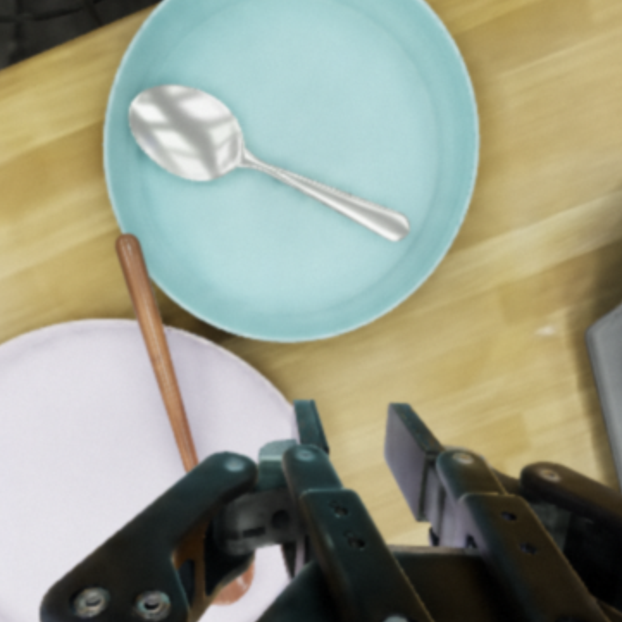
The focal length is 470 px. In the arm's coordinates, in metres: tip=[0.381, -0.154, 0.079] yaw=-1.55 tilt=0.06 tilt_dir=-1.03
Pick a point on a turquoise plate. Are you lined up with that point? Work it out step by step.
Turquoise plate: at (245, 242)
Going straight down, the gripper lands at: (303, 346)
Error right in the image ≈ -0.037 m
Error up in the image ≈ 0.060 m
Image right, in the arm's axes = (cos(yaw), sin(yaw)) = (cos(-1.55), sin(-1.55)) = (0.021, -1.000)
Image up, in the arm's axes = (-sin(yaw), cos(yaw)) = (1.000, 0.021)
Move = error right · image right + error up · image up = -0.037 · (0.021, -1.000) + 0.060 · (1.000, 0.021) = (0.059, 0.038) m
Goal = tip + move = (0.381, -0.154) + (0.059, 0.038) = (0.440, -0.116) m
Length of the move = √(0.059² + 0.038²) = 0.070 m
Lined up (within 0.02 m)? 0.070 ≥ 0.02, so no
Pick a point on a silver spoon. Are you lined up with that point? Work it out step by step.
Silver spoon: at (211, 131)
Going straight down, the gripper lands at: (303, 346)
Error right in the image ≈ -0.056 m
Error up in the image ≈ 0.115 m
Image right, in the arm's axes = (cos(yaw), sin(yaw)) = (cos(-1.55), sin(-1.55)) = (0.021, -1.000)
Image up, in the arm's axes = (-sin(yaw), cos(yaw)) = (1.000, 0.021)
Move = error right · image right + error up · image up = -0.056 · (0.021, -1.000) + 0.115 · (1.000, 0.021) = (0.114, 0.058) m
Goal = tip + move = (0.381, -0.154) + (0.114, 0.058) = (0.495, -0.096) m
Length of the move = √(0.114² + 0.058²) = 0.128 m
Lined up (within 0.02 m)? 0.128 ≥ 0.02, so no
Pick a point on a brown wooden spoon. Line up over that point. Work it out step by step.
Brown wooden spoon: at (152, 319)
Going straight down, the gripper lands at: (303, 346)
Error right in the image ≈ -0.083 m
Error up in the image ≈ 0.021 m
Image right, in the arm's axes = (cos(yaw), sin(yaw)) = (cos(-1.55), sin(-1.55)) = (0.021, -1.000)
Image up, in the arm's axes = (-sin(yaw), cos(yaw)) = (1.000, 0.021)
Move = error right · image right + error up · image up = -0.083 · (0.021, -1.000) + 0.021 · (1.000, 0.021) = (0.019, 0.083) m
Goal = tip + move = (0.381, -0.154) + (0.019, 0.083) = (0.400, -0.071) m
Length of the move = √(0.019² + 0.083²) = 0.085 m
Lined up before moving (within 0.02 m)? 0.085 ≥ 0.02, so no
